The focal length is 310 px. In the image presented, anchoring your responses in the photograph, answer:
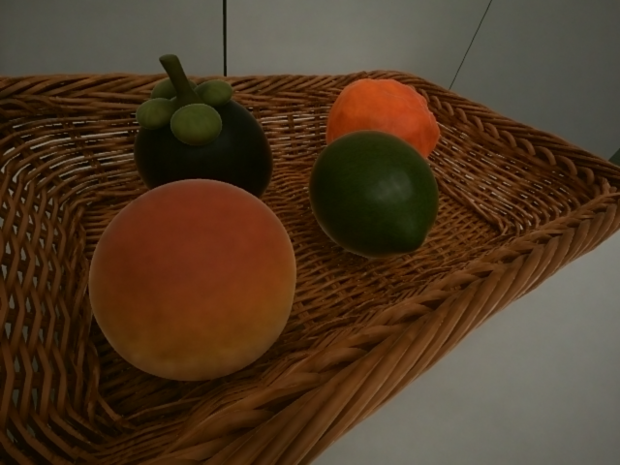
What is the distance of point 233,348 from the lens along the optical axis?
89 mm

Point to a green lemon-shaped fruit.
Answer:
(381, 199)

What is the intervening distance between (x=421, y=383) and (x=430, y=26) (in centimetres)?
49.7

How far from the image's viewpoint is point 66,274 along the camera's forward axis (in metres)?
0.13

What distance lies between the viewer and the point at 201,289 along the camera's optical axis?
81mm

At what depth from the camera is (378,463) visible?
0.12 m

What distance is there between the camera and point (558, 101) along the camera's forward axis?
23.12 inches

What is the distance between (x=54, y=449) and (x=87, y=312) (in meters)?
0.05

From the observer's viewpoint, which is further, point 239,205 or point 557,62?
point 557,62

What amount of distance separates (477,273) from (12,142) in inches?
8.04

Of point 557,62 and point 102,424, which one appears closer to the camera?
point 102,424

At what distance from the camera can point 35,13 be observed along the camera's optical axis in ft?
0.72

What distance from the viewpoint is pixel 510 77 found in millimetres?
558

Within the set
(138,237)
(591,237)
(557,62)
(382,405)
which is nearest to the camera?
(382,405)

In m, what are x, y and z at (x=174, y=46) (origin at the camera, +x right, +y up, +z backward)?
(-0.127, 0.174, -0.289)

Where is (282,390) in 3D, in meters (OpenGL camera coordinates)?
(-0.006, -0.032, -0.062)

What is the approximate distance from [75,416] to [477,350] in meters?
0.17

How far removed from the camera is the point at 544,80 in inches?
22.13
